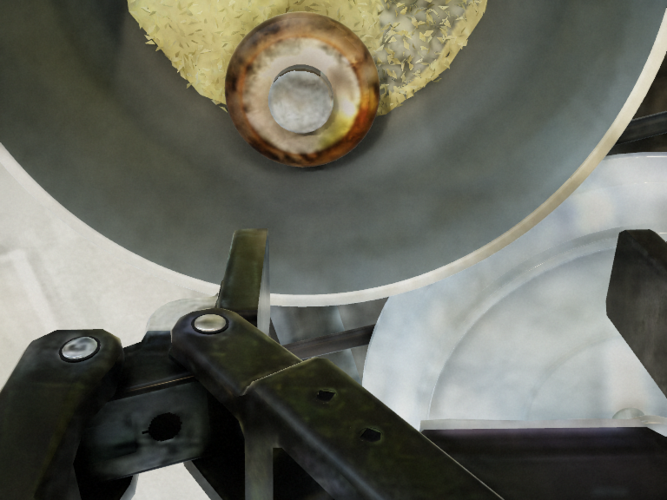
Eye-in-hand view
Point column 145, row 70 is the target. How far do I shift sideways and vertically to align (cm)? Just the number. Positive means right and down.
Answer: -9.2, -1.1
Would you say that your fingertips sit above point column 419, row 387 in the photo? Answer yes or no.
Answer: yes
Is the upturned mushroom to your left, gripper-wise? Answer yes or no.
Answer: yes
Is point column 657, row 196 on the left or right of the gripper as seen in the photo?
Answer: right
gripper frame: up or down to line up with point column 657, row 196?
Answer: down
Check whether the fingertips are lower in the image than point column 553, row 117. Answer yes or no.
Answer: yes
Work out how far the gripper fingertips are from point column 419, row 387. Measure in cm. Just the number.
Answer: 18.0
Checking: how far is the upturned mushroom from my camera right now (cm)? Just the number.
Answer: 27.2
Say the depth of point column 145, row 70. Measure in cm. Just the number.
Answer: 29.7
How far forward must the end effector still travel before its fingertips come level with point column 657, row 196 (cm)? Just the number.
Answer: 12.9
